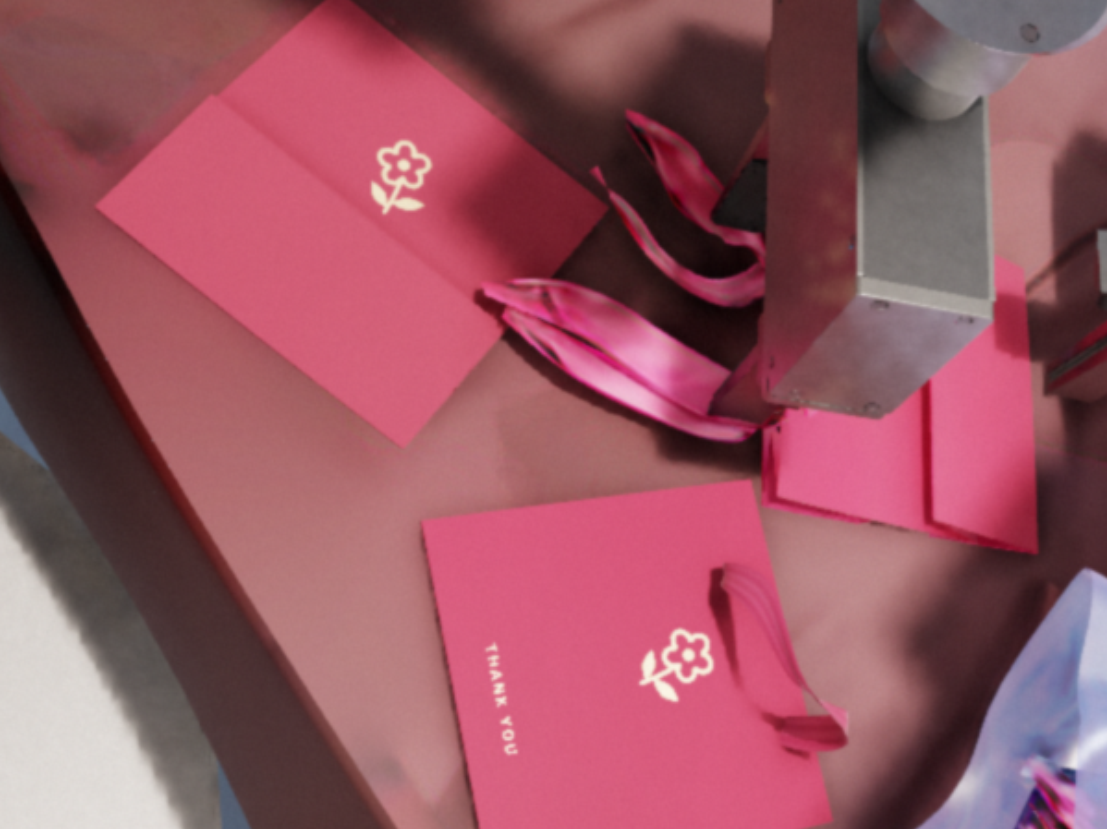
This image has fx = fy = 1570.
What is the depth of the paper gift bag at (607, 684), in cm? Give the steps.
Real span ≈ 11.8 cm
Edge pixels: (456, 713), (792, 650)
Apparent span = √((792 − 456)² + (713 − 650)²) = 342 px
Distance = focal length × real span ÷ apparent span = 1570 × 11.8 ÷ 342 = 54.2 cm
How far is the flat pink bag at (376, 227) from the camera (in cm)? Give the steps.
Real span ≈ 13.7 cm
Edge pixels: (210, 95), (504, 330)
Apparent span = √((504 − 210)² + (330 − 95)²) = 376 px
Distance = focal length × real span ÷ apparent span = 1570 × 13.7 ÷ 376 = 57.2 cm
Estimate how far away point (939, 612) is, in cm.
64.2
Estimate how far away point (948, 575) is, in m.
0.65
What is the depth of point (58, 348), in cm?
55.3
